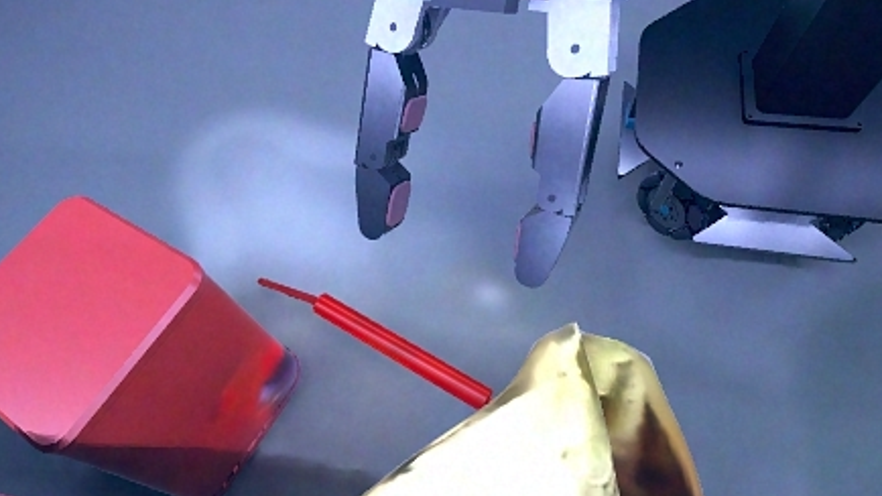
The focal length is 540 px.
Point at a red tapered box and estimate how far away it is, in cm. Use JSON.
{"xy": [171, 344], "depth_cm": 73.7}
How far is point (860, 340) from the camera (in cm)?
99.9
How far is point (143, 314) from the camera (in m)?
0.713
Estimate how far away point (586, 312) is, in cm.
109.8
